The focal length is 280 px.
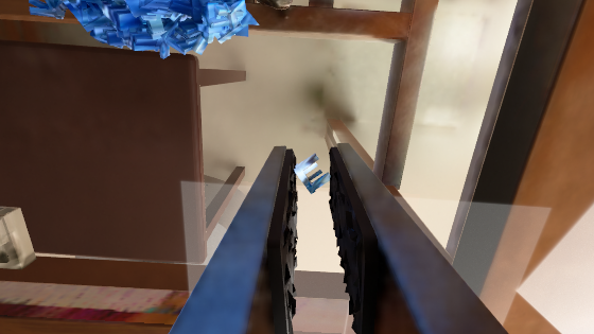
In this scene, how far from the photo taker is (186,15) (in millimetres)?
92

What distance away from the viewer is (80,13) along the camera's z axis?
9.0cm

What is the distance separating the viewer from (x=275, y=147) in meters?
0.086

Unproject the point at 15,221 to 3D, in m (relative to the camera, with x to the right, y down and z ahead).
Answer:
(-0.123, 0.024, 0.122)

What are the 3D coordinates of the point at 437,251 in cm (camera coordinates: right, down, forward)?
(1.8, 1.1, 3.5)

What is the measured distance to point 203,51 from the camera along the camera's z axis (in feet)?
0.332

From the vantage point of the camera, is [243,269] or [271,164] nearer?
[243,269]

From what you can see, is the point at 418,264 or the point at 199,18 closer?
the point at 418,264

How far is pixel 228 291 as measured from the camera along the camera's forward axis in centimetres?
3.0

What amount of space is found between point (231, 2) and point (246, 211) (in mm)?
79

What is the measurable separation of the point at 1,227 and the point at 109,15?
0.339 feet

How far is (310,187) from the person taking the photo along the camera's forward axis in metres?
0.087

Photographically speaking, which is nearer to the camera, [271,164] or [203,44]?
[271,164]

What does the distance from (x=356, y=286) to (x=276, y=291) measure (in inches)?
0.53

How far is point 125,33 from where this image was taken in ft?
0.294

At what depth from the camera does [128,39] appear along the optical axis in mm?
91

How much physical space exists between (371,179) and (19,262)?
161 millimetres
